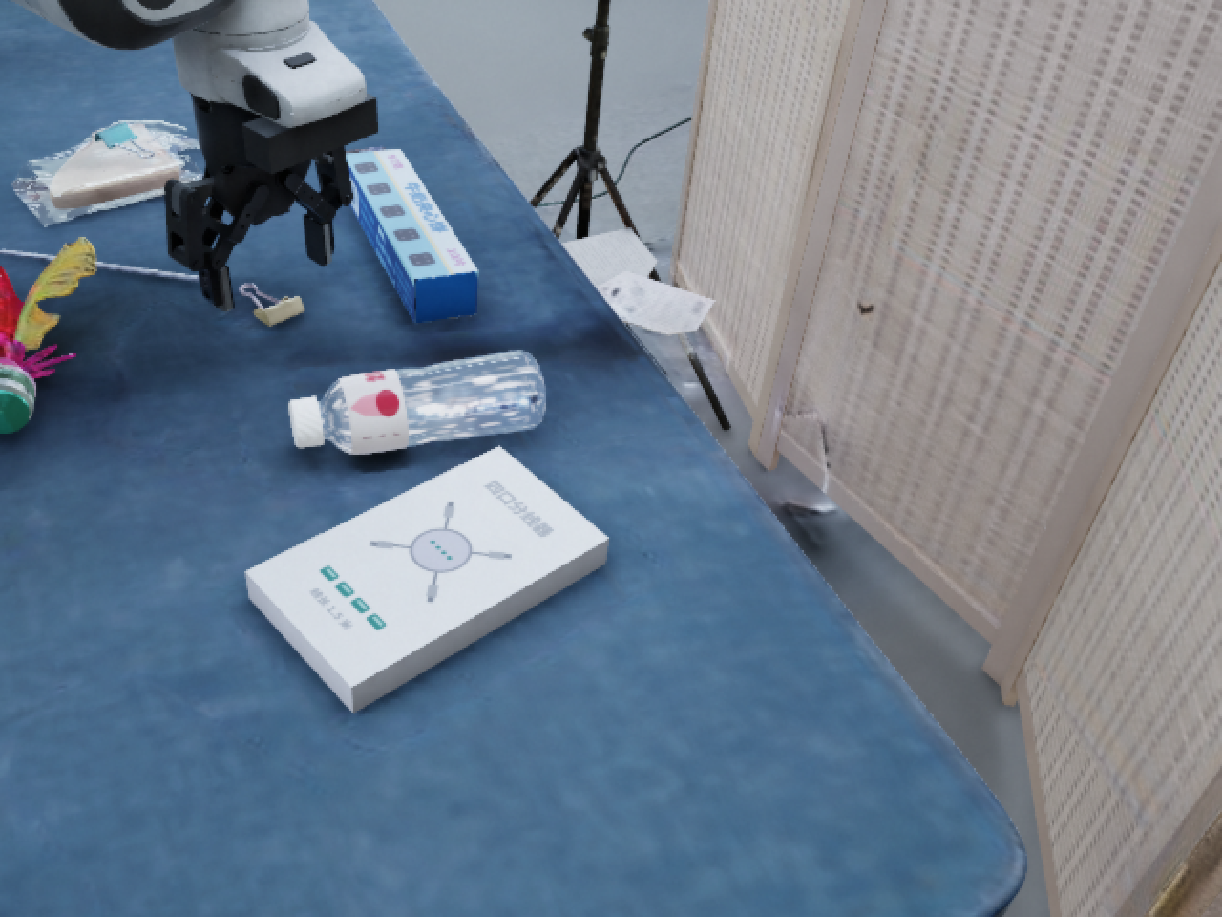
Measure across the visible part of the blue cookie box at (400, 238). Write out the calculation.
Physical size ≈ 6.6 cm
Endpoints: (376, 252), (442, 215)
Size in pixels = √((442 - 376)² + (252 - 215)²) = 76 px
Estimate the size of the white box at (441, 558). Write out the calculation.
Physical size ≈ 19.2 cm
Endpoints: (292, 647), (553, 492)
Size in pixels = √((553 - 292)² + (647 - 492)²) = 304 px
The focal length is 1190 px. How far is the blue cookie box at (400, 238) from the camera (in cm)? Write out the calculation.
Depth = focal length · physical size / size in pixels = 1190 · 6.6 / 76 = 103.3 cm
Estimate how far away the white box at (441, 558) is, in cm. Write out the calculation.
Depth = focal length · physical size / size in pixels = 1190 · 19.2 / 304 = 75.2 cm
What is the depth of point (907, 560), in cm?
178.6
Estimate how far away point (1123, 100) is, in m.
1.270
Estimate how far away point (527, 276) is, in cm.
101.1
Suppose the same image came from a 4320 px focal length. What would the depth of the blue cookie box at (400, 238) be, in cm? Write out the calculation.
Depth = focal length · physical size / size in pixels = 4320 · 6.6 / 76 = 375.2 cm
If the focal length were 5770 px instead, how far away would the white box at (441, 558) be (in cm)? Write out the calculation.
Depth = focal length · physical size / size in pixels = 5770 · 19.2 / 304 = 364.4 cm
